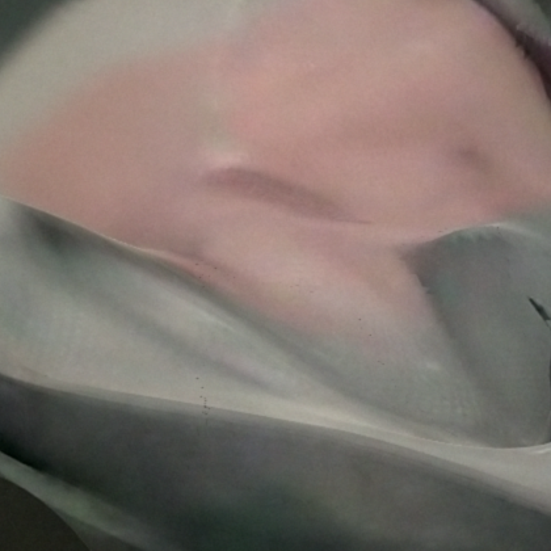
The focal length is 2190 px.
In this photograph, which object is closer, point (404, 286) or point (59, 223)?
point (59, 223)

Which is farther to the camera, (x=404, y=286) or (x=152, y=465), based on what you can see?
(x=404, y=286)

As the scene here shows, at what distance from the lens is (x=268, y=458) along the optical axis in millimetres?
421

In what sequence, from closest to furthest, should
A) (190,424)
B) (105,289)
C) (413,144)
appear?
(190,424), (105,289), (413,144)

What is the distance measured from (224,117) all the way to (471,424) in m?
0.108

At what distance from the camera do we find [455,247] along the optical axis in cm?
53.9

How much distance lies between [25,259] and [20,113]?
5.42 inches

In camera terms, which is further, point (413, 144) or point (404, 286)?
point (413, 144)

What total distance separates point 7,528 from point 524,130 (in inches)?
16.71

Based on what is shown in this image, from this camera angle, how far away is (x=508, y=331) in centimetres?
54.5

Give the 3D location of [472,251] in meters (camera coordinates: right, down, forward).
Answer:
(0.049, -0.006, 0.539)

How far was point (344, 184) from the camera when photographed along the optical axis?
57.9 cm

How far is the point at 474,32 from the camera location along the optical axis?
61.7 cm

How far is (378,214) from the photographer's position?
0.569 m

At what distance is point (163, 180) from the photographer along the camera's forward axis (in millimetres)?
558

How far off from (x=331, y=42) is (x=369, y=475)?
0.209 meters

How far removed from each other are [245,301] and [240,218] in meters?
0.041

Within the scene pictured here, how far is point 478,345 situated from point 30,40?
0.469ft

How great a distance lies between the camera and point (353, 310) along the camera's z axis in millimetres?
536

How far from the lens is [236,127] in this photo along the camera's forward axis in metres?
0.579

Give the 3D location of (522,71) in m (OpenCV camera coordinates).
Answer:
(0.070, -0.058, 0.617)

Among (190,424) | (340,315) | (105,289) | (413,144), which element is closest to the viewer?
(190,424)

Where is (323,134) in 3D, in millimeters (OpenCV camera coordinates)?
(13, -38, 586)
